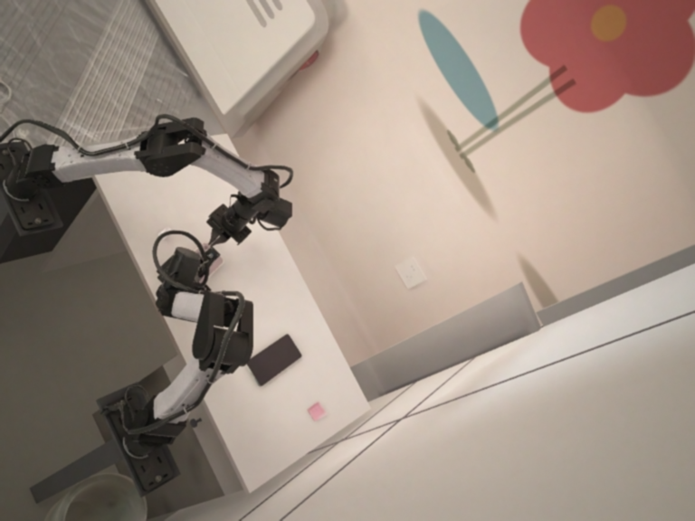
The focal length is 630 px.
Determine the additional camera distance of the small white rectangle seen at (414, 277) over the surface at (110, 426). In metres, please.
approximately 0.71 m
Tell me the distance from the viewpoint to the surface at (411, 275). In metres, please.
approximately 2.03 m
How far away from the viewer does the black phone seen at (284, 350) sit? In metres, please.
approximately 1.67 m
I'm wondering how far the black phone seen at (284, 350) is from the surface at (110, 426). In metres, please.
approximately 0.50 m
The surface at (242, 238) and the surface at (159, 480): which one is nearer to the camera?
the surface at (159, 480)
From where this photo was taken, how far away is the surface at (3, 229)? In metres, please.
approximately 1.51 m
